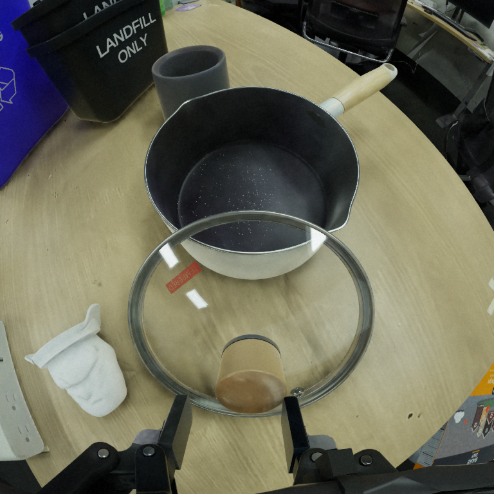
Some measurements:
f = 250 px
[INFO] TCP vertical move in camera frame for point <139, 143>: Up
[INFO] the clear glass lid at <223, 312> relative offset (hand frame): 1 centimeter to the left, 5 centimeters up and 2 centimeters forward
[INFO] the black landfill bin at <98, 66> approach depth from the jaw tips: 12 centimeters
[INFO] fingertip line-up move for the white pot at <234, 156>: 1 centimeter to the left and 17 centimeters up
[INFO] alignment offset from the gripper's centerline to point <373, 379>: 12 centimeters to the right and 5 centimeters down
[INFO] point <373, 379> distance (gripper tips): 15 centimeters
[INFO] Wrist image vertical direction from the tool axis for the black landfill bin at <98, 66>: Up
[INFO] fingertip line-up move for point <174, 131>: 6 centimeters to the left and 18 centimeters up
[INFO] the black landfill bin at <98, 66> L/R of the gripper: Left
